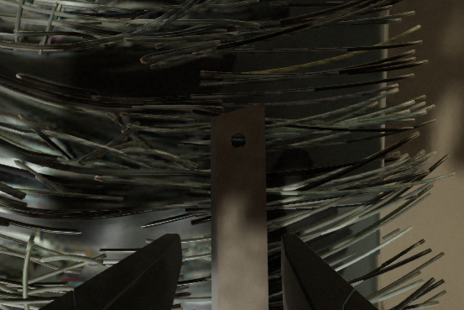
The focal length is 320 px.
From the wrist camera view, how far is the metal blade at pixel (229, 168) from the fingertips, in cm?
2.6 centimeters
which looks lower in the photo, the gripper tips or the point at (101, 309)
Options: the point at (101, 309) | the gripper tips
the point at (101, 309)
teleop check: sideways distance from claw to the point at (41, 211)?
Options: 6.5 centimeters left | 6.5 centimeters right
6.5 centimeters left
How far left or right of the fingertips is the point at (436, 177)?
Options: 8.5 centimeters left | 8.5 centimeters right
8.5 centimeters right
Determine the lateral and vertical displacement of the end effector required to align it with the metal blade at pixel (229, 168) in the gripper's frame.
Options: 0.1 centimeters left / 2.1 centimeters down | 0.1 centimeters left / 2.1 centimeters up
0.1 centimeters left / 2.1 centimeters up
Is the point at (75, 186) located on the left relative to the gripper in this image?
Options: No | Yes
Yes
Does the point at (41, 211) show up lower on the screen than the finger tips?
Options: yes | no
no
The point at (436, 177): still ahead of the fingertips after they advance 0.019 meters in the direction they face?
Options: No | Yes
Yes
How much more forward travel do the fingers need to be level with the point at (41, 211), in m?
0.012 meters
